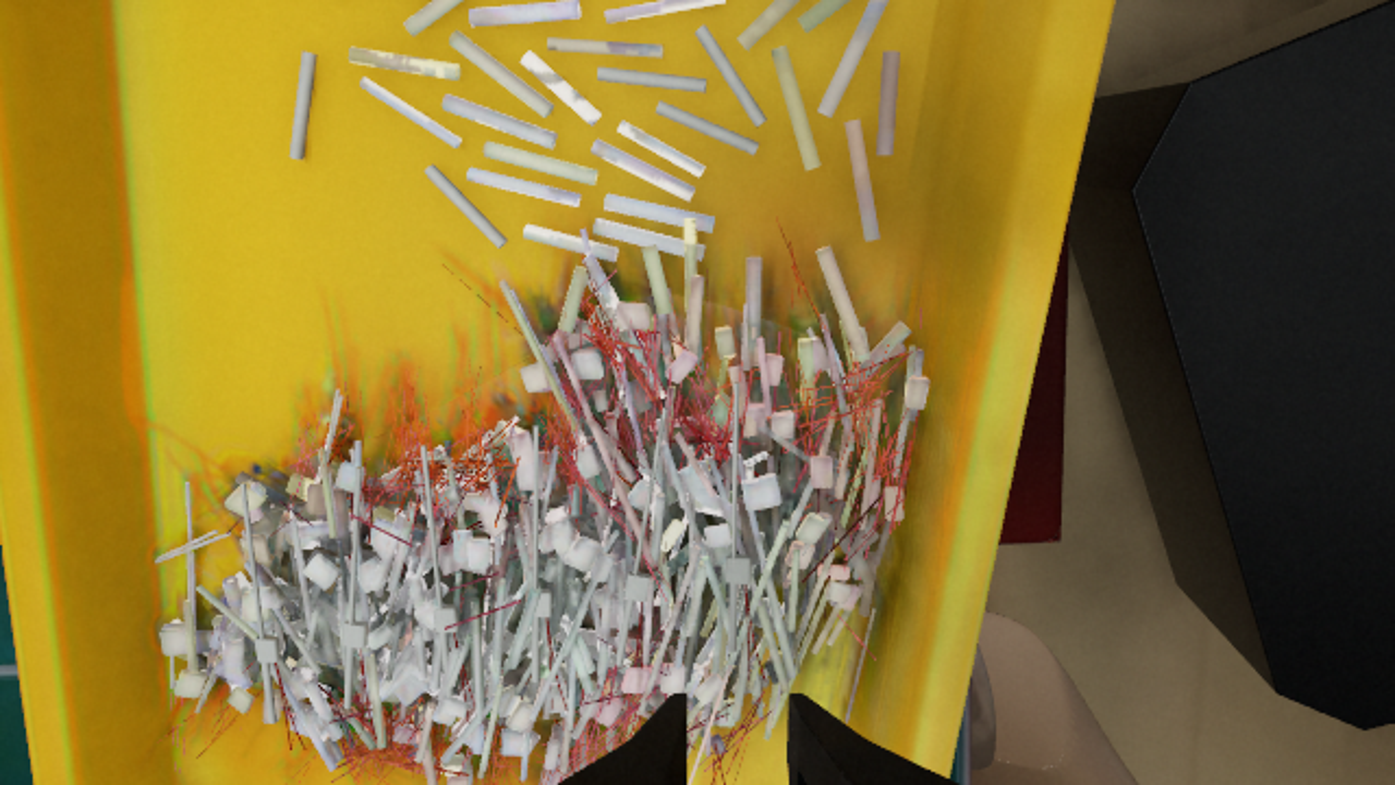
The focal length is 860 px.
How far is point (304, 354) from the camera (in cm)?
24.5
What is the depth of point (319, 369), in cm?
24.5
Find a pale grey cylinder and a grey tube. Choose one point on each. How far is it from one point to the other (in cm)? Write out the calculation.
Pale grey cylinder: at (543, 138), depth ≈ 21.9 cm
Grey tube: at (306, 99), depth ≈ 22.2 cm
Difference across the image ≈ 6.3 cm
Depth difference = 22.2 - 21.9 = 0.3 cm
Total distance = sqrt(difference across the image^2 + depth difference^2) = sqrt(6.3^2 + 0.3^2) = 6.3 cm
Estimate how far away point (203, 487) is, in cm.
25.9
